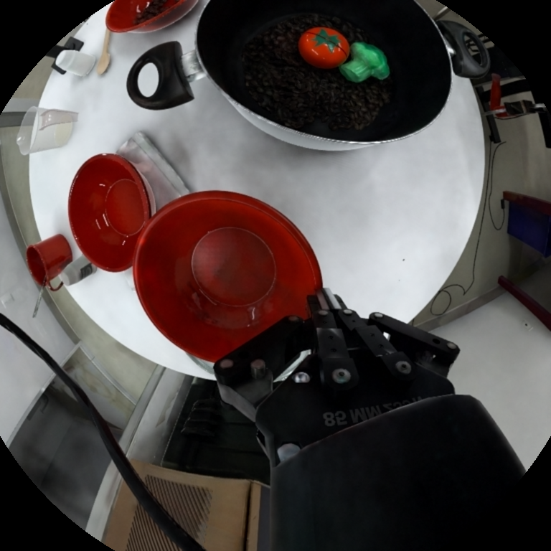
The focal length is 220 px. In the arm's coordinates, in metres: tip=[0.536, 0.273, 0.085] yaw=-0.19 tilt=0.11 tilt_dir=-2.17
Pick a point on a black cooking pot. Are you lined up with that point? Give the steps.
Black cooking pot: pixel (220, 52)
Where the gripper would land: (304, 244)
Offset right in the image ≈ -0.103 m
Offset up in the image ≈ 0.252 m
Image right, in the arm's axes = (cos(yaw), sin(yaw)) = (cos(-0.19), sin(-0.19)) = (0.982, -0.189)
Image up, in the arm's axes = (-sin(yaw), cos(yaw)) = (0.189, 0.982)
Move = offset right × image right + offset up × image up = -0.103 × (0.982, -0.189) + 0.252 × (0.189, 0.982) = (-0.054, 0.267) m
Goal = tip + move = (0.536, 0.273) + (-0.054, 0.267) = (0.482, 0.540) m
Distance to move = √((-0.054)² + 0.267²) = 0.272 m
Lined up (within 0.02 m)? 0.272 ≥ 0.02, so no
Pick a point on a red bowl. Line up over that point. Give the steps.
Red bowl: pixel (118, 197)
Where the gripper would land: (304, 244)
Offset right in the image ≈ -0.274 m
Offset up in the image ≈ 0.082 m
Image right, in the arm's axes = (cos(yaw), sin(yaw)) = (cos(-0.19), sin(-0.19)) = (0.982, -0.189)
Image up, in the arm's axes = (-sin(yaw), cos(yaw)) = (0.189, 0.982)
Move = offset right × image right + offset up × image up = -0.274 × (0.982, -0.189) + 0.082 × (0.189, 0.982) = (-0.254, 0.132) m
Goal = tip + move = (0.536, 0.273) + (-0.254, 0.132) = (0.282, 0.405) m
Distance to move = √((-0.254)² + 0.132²) = 0.286 m
Lined up before the move (within 0.02 m)? 0.286 ≥ 0.02, so no
